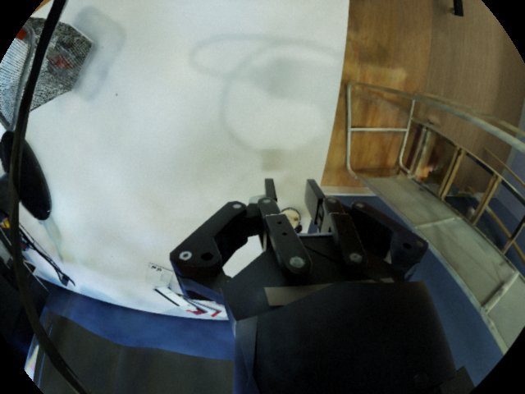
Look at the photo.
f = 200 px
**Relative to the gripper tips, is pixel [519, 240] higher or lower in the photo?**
In the photo, pixel [519, 240] appears lower than the gripper tips.

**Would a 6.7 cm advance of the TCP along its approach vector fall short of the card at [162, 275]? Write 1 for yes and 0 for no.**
1

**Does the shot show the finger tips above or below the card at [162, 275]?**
The finger tips appear above the card at [162, 275] in the shot.

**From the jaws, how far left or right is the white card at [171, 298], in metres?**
I'd say 0.24 m left.

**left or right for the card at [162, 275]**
For the card at [162, 275], it's left.

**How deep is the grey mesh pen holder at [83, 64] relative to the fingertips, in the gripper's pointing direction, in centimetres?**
4 cm.

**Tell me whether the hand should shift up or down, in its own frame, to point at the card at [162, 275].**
Go down.

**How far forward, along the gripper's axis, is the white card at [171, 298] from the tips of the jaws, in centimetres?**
I'd say 11 cm.

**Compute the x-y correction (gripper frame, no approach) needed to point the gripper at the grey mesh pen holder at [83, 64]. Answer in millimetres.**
Go 229 mm left and 150 mm up.

